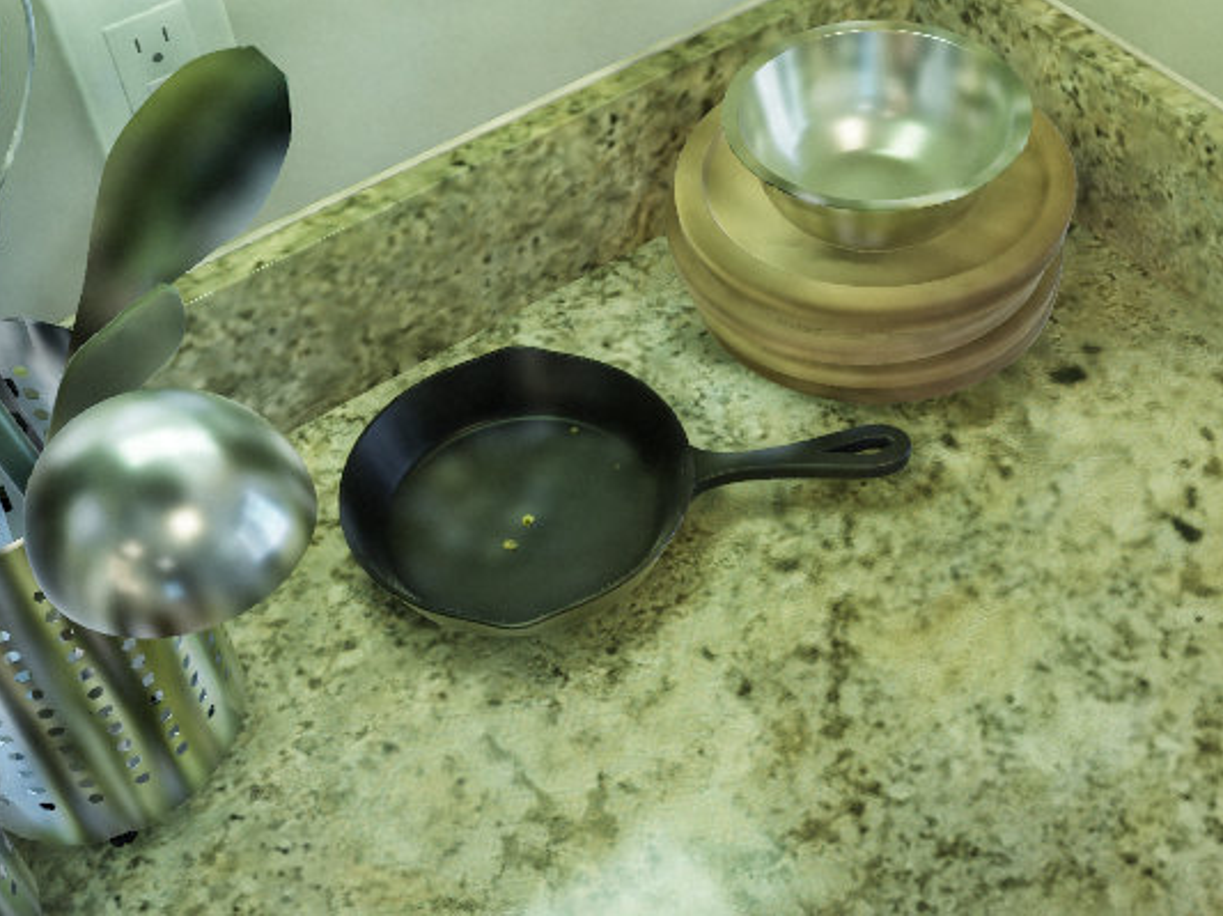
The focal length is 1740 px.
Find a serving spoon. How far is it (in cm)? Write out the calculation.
Position in the image: (198, 161)
Opposite edges: (108, 155), (208, 255)
Apparent size = sqrt((208 - 108)^2 + (255 - 155)^2) = 141 px
Actual size: about 4.9 cm
Distance = focal length * actual size / apparent size = 1740 * 4.9 / 141 = 60.5 cm
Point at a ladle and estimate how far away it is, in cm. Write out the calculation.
Position in the image: (187, 464)
Opposite edges: (22, 513), (316, 513)
Apparent size = 316 - 22 = 294 px
Actual size: about 8.4 cm
Distance = focal length * actual size / apparent size = 1740 * 8.4 / 294 = 49.7 cm
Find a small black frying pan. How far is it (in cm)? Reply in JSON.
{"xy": [567, 478], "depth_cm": 81.2}
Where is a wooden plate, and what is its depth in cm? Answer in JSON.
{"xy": [873, 377], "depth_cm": 81.1}
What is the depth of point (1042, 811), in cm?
69.2
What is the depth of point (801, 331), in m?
0.794
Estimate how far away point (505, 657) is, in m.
0.752
